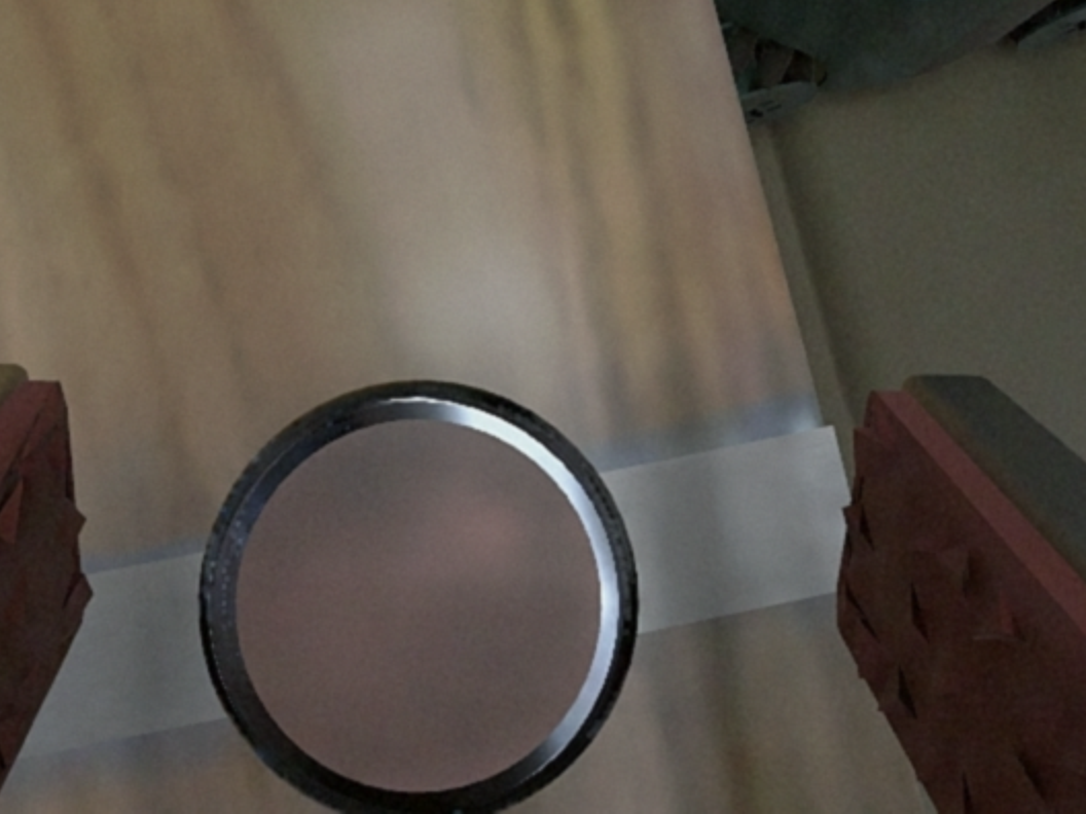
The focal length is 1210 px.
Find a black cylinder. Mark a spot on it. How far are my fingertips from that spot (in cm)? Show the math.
Where the fingertips would meet: at (463, 504), depth ≈ 7.5 cm
Black cylinder: at (484, 582), depth ≈ 5.0 cm
Ahead = object depth - fingertip depth = 5.0 - 7.5 = -2.5 cm
Right of the fingertips ≈ 0.1 cm
Down from the fingertips ≈ -0.1 cm
Straight-line distance = √(ahead² + right² + down²) = √((-2.5)² + 0.1² + (-0.1)²) = 2.5 cm
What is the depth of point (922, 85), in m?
1.057
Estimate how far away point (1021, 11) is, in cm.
88.8
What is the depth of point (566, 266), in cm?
13.0
